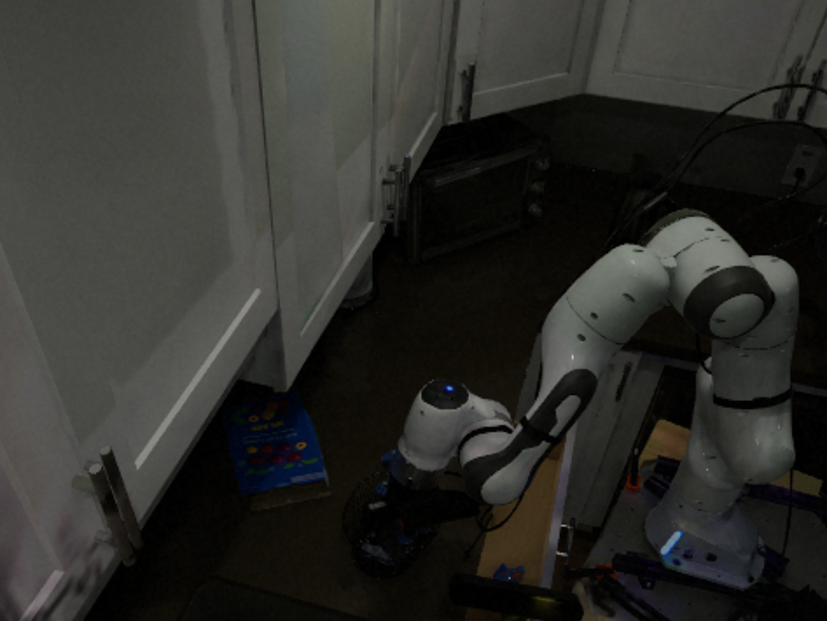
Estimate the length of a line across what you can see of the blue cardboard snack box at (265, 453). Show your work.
Real size ~ 17.7 cm
Endpoints: (232, 462), (317, 441)
Size in pixels = sqrt((317 - 232)**2 + (462 - 441)**2) = 88 px
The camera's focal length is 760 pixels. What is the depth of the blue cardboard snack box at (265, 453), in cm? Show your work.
Distance from the camera = focal length * real size / size in pixels = 760 * 17.7 / 88 = 152.9 cm
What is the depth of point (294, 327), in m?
1.063
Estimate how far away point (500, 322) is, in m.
1.932
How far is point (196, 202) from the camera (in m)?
0.728
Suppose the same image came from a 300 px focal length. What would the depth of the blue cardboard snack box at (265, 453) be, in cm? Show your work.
Distance from the camera = focal length * real size / size in pixels = 300 * 17.7 / 88 = 60.3 cm
